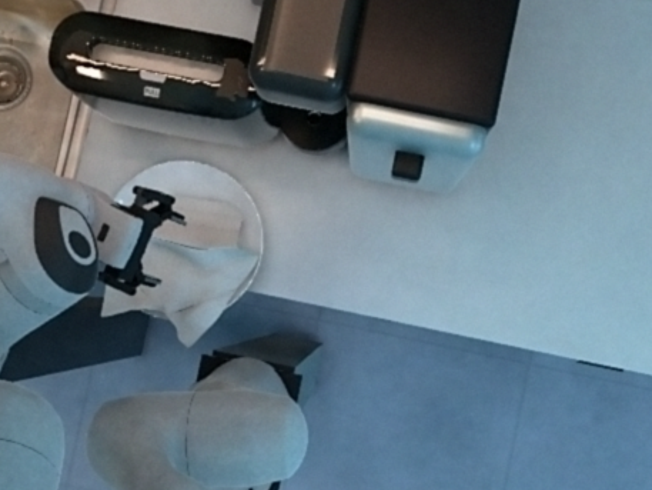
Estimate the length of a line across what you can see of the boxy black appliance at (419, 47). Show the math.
Actual size ≈ 18.1 cm
Endpoints: (358, 35), (507, 65)
Size in the image = sqrt((507 - 358)^2 + (65 - 35)^2) = 152 px
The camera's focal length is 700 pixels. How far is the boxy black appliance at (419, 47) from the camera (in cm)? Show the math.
Depth = focal length * actual size / size in the image = 700 * 18.1 / 152 = 83.4 cm
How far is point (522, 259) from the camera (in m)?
1.132
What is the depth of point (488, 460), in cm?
196.6
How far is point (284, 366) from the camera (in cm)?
116.5
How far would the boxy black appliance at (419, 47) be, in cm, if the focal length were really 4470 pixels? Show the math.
Depth = focal length * actual size / size in the image = 4470 * 18.1 / 152 = 532.3 cm
